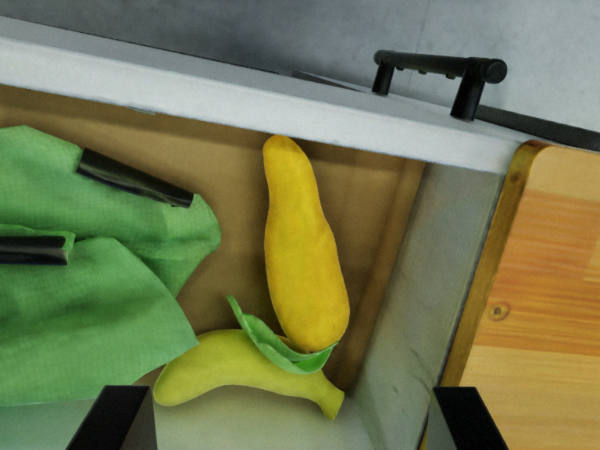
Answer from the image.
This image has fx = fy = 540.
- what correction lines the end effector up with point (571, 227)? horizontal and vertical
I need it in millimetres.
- Right: 98 millimeters, up: 0 millimeters
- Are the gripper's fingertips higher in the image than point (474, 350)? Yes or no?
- No
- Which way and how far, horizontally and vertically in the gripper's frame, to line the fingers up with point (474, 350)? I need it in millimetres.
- Right: 66 millimeters, down: 46 millimeters
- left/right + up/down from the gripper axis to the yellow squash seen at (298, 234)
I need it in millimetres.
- Right: 1 millimeter, down: 14 millimeters
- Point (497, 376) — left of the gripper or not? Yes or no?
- No
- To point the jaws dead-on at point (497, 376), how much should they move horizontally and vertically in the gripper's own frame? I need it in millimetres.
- Right: 77 millimeters, down: 59 millimeters
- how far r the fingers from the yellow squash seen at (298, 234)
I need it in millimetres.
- About 140 millimeters
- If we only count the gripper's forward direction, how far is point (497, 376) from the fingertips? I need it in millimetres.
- About 104 millimeters
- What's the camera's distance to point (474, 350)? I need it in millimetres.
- About 201 millimeters
